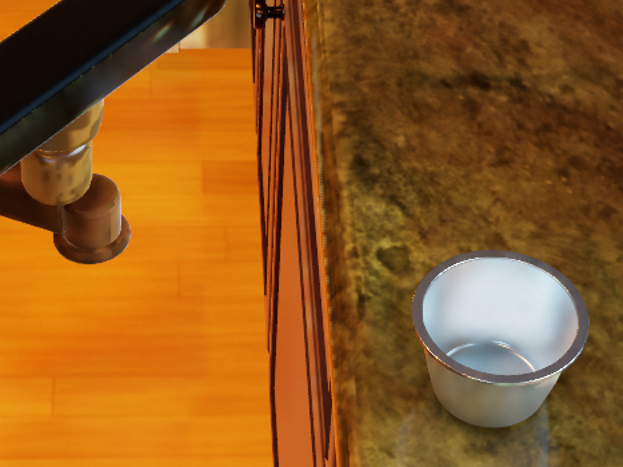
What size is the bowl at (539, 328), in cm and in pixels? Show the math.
Physical size ≈ 9.0 cm
Edges: (477, 251), (532, 414)
Apparent size = √((532 - 477)² + (414 - 251)²) = 172 px
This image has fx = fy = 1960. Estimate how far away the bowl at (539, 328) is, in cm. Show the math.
Depth = focal length × physical size / apparent size = 1960 × 9.0 / 172 = 102.6 cm
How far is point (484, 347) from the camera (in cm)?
106.1
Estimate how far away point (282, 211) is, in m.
1.732
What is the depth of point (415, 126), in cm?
118.0
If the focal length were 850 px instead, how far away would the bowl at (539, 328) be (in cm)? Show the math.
Depth = focal length × physical size / apparent size = 850 × 9.0 / 172 = 44.5 cm
